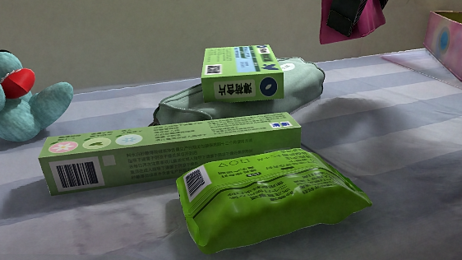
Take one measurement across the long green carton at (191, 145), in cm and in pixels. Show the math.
Physical size ≈ 19.2 cm
Edge pixels: (41, 167), (301, 130)
Size in pixels = √((301 − 41)² + (167 − 130)²) = 263 px
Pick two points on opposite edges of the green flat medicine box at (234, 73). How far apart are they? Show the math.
Physical size ≈ 7.4 cm
Edge pixels: (201, 76), (282, 71)
Size in pixels = √((282 − 201)² + (76 − 71)²) = 81 px
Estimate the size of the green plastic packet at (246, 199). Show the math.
Physical size ≈ 11.1 cm
Edge pixels: (184, 215), (343, 175)
Size in pixels = √((343 − 184)² + (215 − 175)²) = 164 px
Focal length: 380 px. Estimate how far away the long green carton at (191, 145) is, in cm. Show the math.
Distance = focal length × physical size / size in pixels = 380 × 19.2 / 263 = 27.7 cm
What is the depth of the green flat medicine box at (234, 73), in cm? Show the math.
Distance = focal length × physical size / size in pixels = 380 × 7.4 / 81 = 34.7 cm
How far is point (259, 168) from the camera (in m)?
0.26
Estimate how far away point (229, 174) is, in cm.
25.3
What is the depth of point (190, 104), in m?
0.35
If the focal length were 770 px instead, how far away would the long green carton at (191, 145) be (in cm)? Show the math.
Distance = focal length × physical size / size in pixels = 770 × 19.2 / 263 = 56.2 cm
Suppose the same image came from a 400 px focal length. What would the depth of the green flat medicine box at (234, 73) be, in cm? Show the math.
Distance = focal length × physical size / size in pixels = 400 × 7.4 / 81 = 36.5 cm
